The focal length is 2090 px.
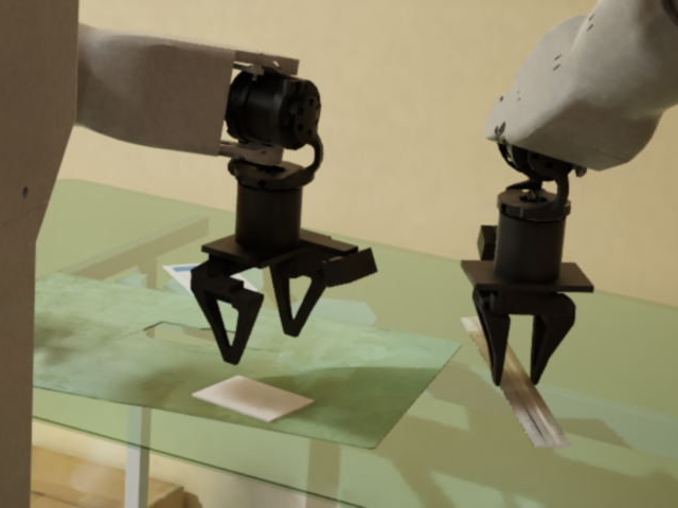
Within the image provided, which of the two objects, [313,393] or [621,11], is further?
[313,393]

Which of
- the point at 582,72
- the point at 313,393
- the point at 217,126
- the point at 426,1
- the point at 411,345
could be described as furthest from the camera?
the point at 426,1

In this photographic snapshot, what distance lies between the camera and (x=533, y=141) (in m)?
1.664

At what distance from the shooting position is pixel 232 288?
69.99 inches

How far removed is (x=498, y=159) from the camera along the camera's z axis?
7.456ft

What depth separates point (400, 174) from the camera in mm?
2332

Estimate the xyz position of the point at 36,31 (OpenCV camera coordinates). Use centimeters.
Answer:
(-20.3, -14.9, 139.9)

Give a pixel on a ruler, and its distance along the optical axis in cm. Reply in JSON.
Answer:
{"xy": [547, 437], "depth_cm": 170.0}

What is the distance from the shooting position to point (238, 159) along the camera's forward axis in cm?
182.0

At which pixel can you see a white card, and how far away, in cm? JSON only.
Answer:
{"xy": [241, 389], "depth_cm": 187.2}

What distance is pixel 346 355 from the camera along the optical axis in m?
1.982

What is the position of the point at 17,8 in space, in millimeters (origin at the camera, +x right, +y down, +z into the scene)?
(-211, -161, 1367)

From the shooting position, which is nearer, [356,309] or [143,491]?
[356,309]

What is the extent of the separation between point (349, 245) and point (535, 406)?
20.9 centimetres

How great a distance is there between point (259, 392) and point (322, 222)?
0.551 metres

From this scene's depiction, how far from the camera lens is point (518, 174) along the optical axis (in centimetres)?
226.6

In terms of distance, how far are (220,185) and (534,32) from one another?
443mm

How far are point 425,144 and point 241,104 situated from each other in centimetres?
57.1

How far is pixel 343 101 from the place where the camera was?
2344mm
